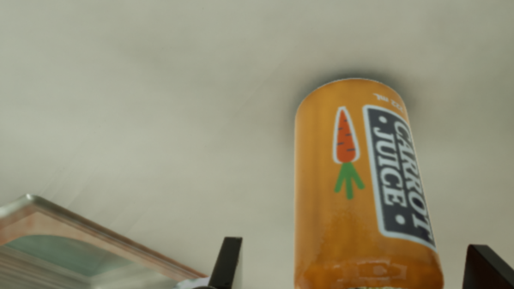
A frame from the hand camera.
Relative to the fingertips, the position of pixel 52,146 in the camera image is higher.
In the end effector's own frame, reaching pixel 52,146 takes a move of 166 millimeters left, 24 millimeters up and 83 millimeters forward.
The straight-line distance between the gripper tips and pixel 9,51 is 178 millimeters.
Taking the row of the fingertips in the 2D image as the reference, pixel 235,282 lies below it.
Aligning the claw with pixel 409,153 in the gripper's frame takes 27 millimeters right and 38 millimeters up.
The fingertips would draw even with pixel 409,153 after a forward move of 11 millimeters.
